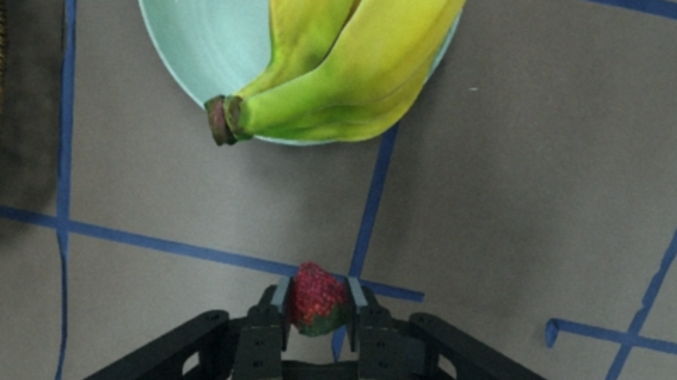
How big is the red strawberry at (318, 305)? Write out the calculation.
Physical span ≈ 3.5 cm
Edge pixels: (318, 265), (318, 336)
Span in the image = 336 − 265 = 71 px
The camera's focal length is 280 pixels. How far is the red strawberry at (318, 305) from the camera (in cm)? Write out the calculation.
Depth = focal length × physical span / span in the image = 280 × 3.5 / 71 = 13.8 cm
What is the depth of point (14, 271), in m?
0.233
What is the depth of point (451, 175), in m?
0.212
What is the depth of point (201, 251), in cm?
22.7
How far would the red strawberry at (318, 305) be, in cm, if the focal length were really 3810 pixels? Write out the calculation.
Depth = focal length × physical span / span in the image = 3810 × 3.5 / 71 = 187.8 cm
